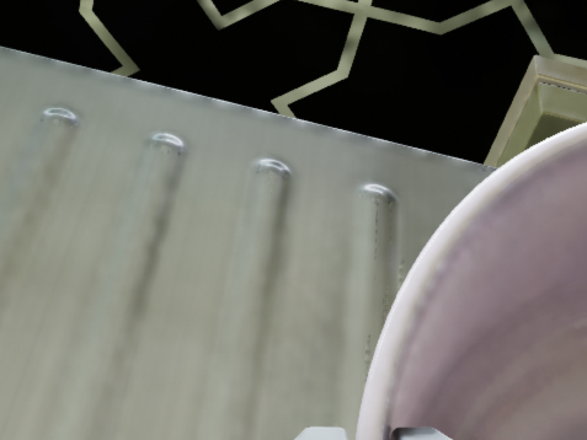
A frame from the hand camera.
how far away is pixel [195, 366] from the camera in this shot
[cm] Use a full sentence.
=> The camera is separated from pixel [195, 366] by 23.4 cm.
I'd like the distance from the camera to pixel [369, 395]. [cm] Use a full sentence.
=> Measured from the camera, pixel [369, 395] is 10.4 cm away.
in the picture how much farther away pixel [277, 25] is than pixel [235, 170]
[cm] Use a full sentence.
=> The offset in depth of pixel [277, 25] relative to pixel [235, 170] is 16.0 cm.
